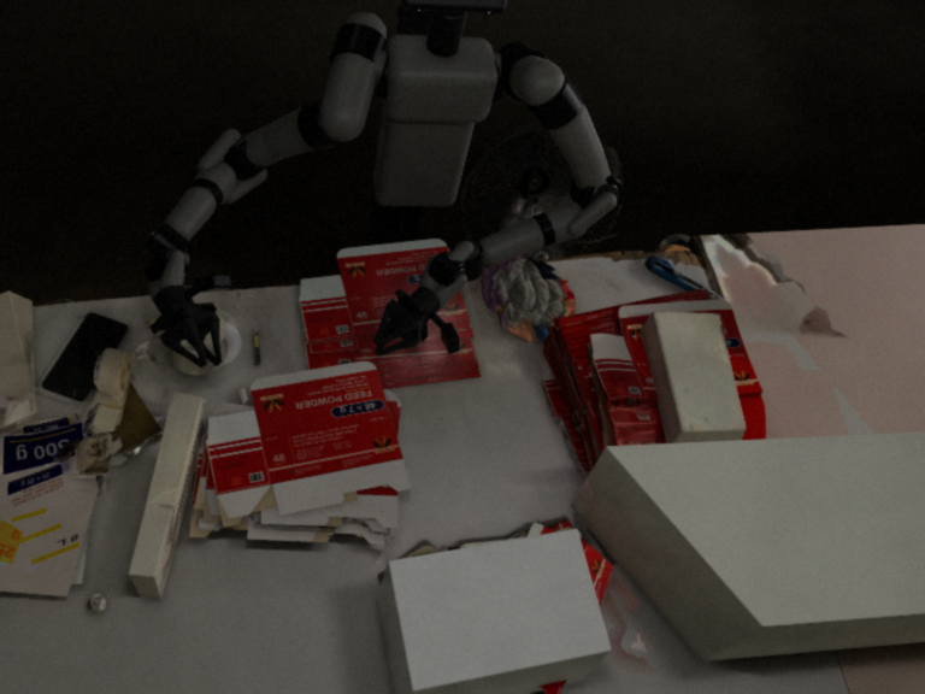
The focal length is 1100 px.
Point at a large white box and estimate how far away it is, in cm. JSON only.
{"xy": [808, 566], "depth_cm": 165.9}
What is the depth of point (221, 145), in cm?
205.0
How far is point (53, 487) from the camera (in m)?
1.844
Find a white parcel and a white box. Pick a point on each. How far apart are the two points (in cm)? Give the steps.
White parcel: pixel (490, 617), depth ≈ 167.3 cm
White box: pixel (176, 486), depth ≈ 177.9 cm
Offset across the image ≈ 54.0 cm
Depth offset = 177.9 − 167.3 = 10.6 cm
Total distance = √(offset across the image² + depth offset²) = √(54.0² + 10.6²) = 55.0 cm
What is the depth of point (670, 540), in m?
1.706
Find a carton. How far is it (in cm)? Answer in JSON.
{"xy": [247, 525], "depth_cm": 182.4}
